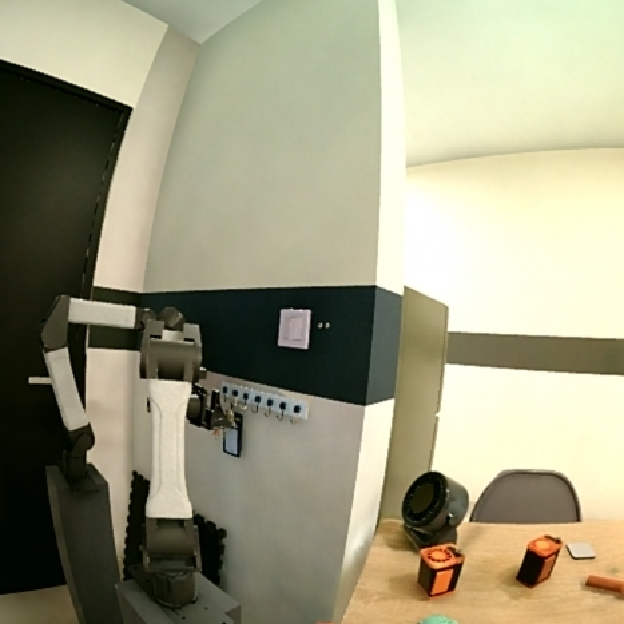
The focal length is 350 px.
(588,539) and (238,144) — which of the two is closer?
(588,539)

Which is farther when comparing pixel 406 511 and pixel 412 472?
pixel 412 472

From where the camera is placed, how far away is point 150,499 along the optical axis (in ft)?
1.277

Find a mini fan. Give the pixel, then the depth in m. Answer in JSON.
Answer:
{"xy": [434, 565], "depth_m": 0.472}

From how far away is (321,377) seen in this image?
759 mm

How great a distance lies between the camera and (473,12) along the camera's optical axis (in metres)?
1.069

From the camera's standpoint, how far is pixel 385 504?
91.8cm

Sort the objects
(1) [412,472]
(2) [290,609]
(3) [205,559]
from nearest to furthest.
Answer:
(2) [290,609]
(3) [205,559]
(1) [412,472]

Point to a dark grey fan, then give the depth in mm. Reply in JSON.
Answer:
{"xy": [433, 505], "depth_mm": 645}

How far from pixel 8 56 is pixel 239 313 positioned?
141.1 cm

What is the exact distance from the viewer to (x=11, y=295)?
3.000ft

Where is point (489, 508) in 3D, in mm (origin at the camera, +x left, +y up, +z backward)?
(-635, -695, -997)

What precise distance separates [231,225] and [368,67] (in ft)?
1.986

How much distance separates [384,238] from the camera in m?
0.730

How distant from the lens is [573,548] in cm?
53.3

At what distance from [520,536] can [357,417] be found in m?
0.567

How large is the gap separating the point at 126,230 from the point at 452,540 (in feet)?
4.989

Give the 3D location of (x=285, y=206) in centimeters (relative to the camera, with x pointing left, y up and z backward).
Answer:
(6.9, 27.6, -88.5)

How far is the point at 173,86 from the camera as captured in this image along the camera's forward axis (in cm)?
136.6
